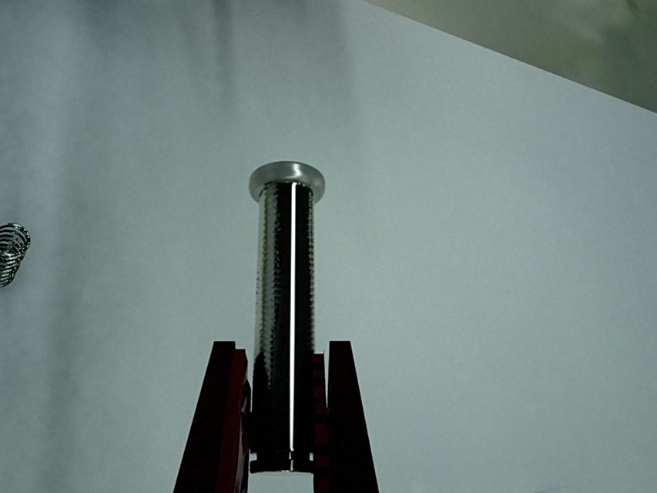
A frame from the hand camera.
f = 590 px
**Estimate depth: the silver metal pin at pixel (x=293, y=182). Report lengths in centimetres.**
About 12 centimetres from the camera.

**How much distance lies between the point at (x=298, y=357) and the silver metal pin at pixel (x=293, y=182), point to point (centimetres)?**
Straight line: 4 centimetres.

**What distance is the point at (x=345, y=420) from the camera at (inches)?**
4 inches from the camera.

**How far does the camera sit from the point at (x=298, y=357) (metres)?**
Depth: 0.11 metres.

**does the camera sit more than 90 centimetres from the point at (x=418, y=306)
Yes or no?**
no

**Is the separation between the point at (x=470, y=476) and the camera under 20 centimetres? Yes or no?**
no

